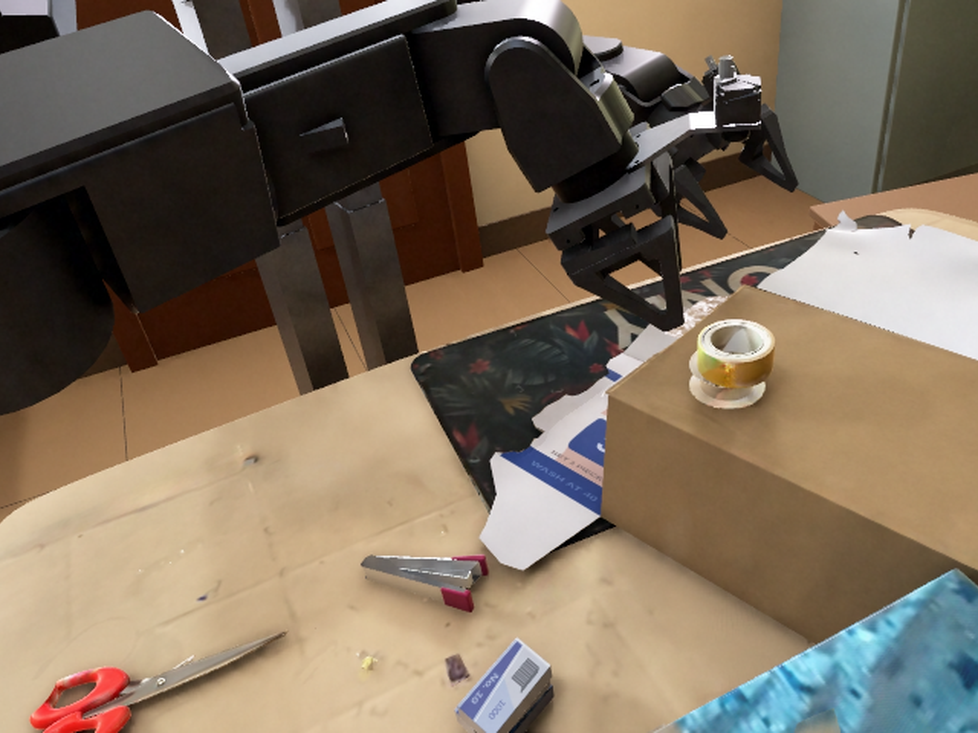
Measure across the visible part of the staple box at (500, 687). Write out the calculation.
Actual size ≈ 3.5 cm
Edges: (484, 673), (526, 709)
Size in pixels = √((526 − 484)² + (709 − 673)²) = 55 px
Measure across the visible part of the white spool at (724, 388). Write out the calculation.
Actual size ≈ 4.7 cm
Edges: (694, 375), (754, 402)
Size in pixels = √((754 − 694)² + (402 − 375)²) = 66 px
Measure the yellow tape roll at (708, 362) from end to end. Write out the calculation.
Actual size ≈ 5.1 cm
Edges: (697, 353), (774, 353)
Size in pixels = 774 − 697 = 77 px
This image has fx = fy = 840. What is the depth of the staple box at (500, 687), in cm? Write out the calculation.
Distance from the camera = focal length × actual size / size in pixels = 840 × 3.5 / 55 = 53.5 cm
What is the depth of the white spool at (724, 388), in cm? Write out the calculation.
Distance from the camera = focal length × actual size / size in pixels = 840 × 4.7 / 66 = 59.8 cm
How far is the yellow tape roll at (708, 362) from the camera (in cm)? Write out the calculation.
Distance from the camera = focal length × actual size / size in pixels = 840 × 5.1 / 77 = 55.6 cm
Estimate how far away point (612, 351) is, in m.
0.878
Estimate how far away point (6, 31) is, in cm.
42.5
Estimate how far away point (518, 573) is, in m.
0.653
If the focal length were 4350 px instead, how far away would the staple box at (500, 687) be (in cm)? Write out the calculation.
Distance from the camera = focal length × actual size / size in pixels = 4350 × 3.5 / 55 = 276.8 cm
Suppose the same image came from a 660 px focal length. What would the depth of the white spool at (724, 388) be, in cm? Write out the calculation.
Distance from the camera = focal length × actual size / size in pixels = 660 × 4.7 / 66 = 47.0 cm
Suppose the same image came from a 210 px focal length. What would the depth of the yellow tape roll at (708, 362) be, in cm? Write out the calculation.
Distance from the camera = focal length × actual size / size in pixels = 210 × 5.1 / 77 = 13.9 cm
